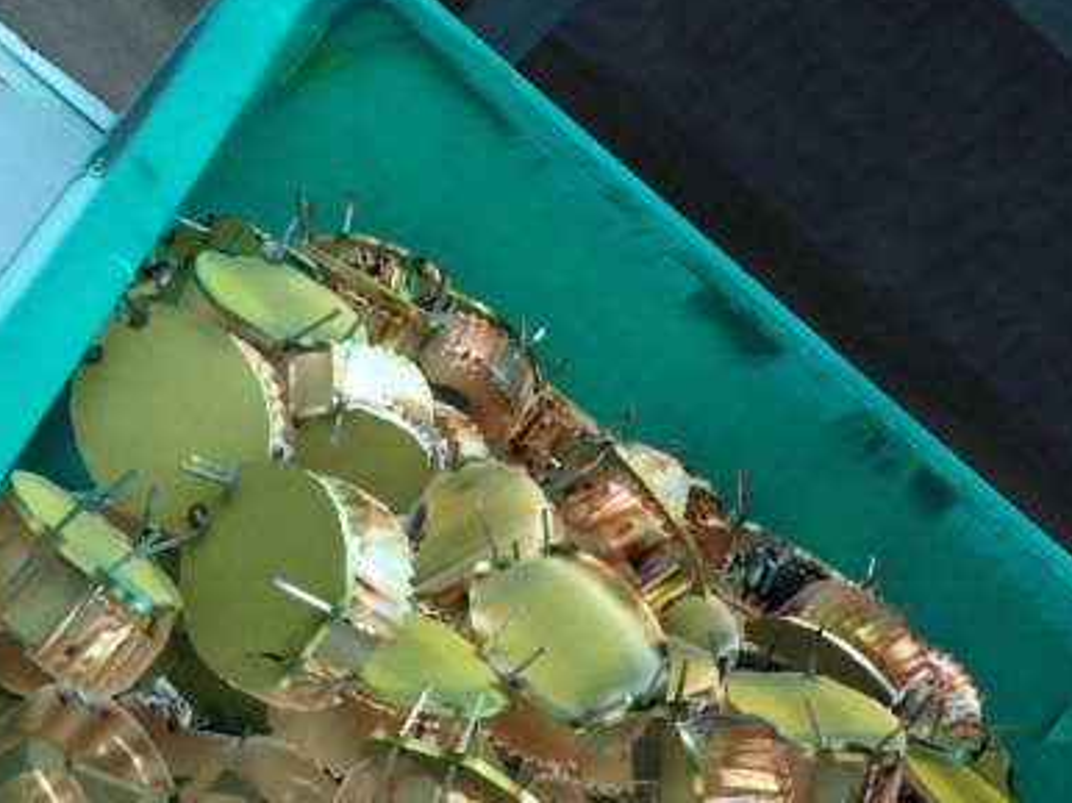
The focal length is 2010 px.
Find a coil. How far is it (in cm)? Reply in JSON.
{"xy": [320, 570], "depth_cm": 25.4}
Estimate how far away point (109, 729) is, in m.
0.274
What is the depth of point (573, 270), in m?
0.424
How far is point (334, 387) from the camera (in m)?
0.296
